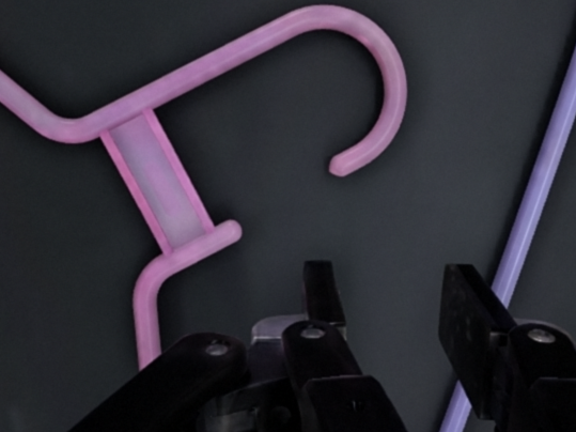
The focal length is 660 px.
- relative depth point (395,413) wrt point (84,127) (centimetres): -10.2
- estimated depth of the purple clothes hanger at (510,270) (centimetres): 21.8
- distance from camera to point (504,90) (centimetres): 22.0
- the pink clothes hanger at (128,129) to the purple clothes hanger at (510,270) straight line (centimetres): 13.0
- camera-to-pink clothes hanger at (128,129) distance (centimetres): 20.1
